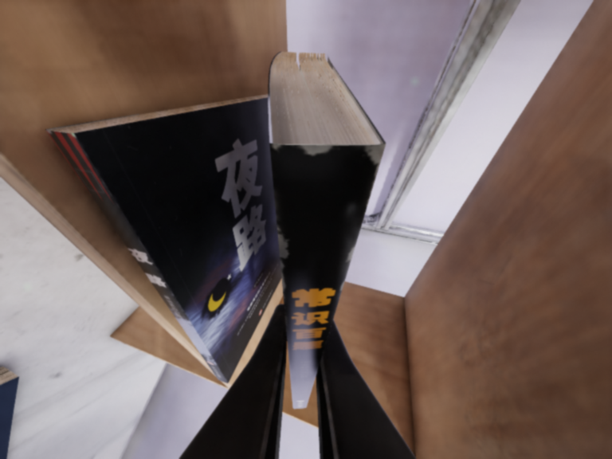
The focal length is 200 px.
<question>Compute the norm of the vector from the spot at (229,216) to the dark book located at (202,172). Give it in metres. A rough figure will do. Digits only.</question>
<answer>0.04</answer>
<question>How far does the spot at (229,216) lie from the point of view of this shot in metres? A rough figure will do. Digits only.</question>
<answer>0.13</answer>
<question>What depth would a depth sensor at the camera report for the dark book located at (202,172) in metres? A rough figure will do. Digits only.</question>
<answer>0.10</answer>
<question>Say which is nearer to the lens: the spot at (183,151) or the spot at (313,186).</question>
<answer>spot at (313,186)</answer>
